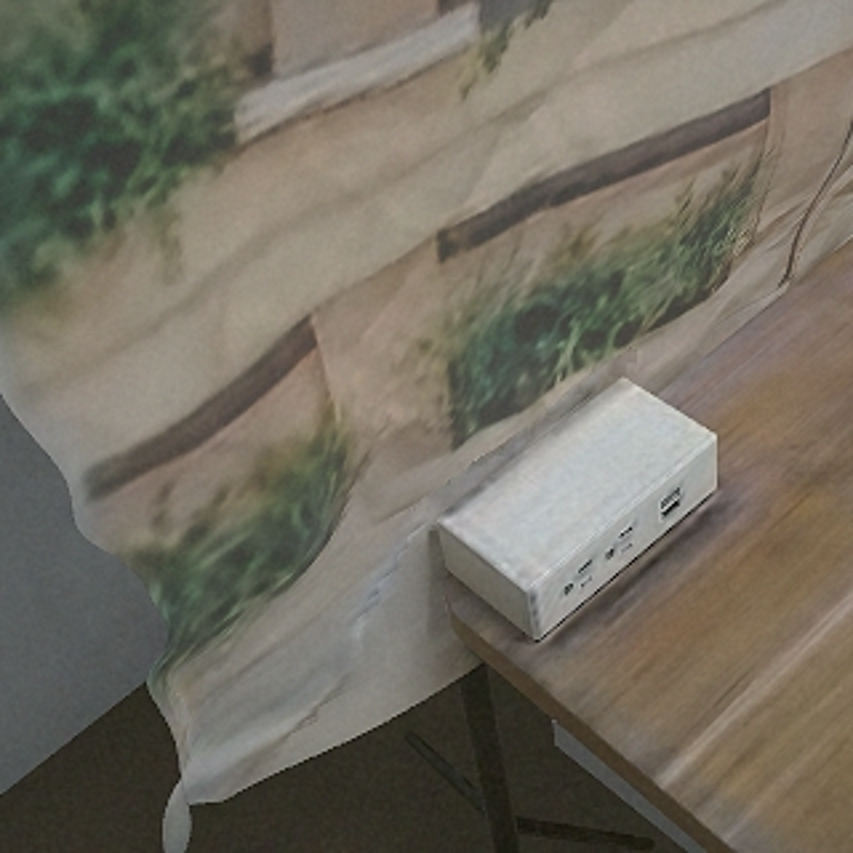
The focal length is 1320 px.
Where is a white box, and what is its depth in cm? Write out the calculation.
Pixel: (633, 470)
Endpoints: (474, 591), (683, 413)
Size in pixels = √((683 - 474)² + (591 - 413)²) = 275 px
Real size ≈ 14.7 cm
Distance = focal length × real size / size in pixels = 1320 × 14.7 / 275 = 70.6 cm
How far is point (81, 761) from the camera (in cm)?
163.4
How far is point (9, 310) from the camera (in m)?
0.411
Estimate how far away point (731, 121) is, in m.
0.653
